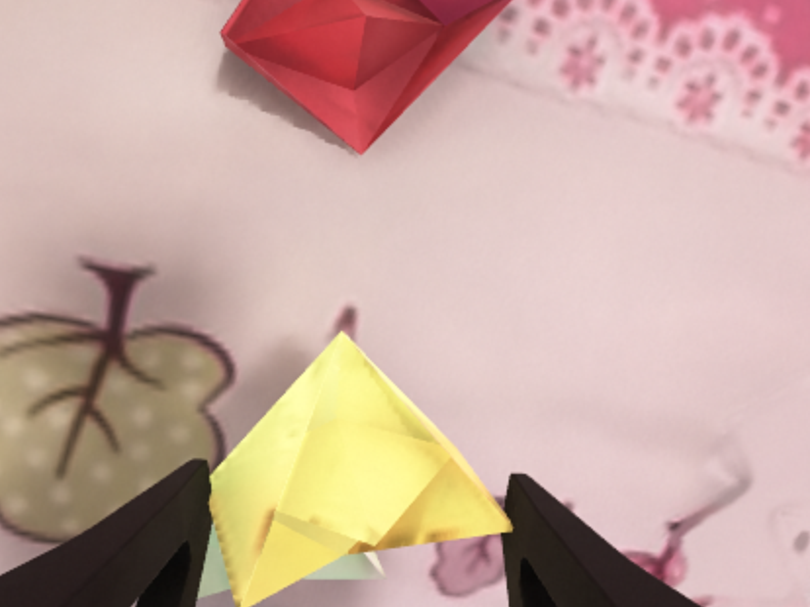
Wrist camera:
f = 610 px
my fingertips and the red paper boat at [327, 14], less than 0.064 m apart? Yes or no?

No.

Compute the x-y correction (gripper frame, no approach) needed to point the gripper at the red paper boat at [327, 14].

Left: 0.008 m; up: 0.078 m.

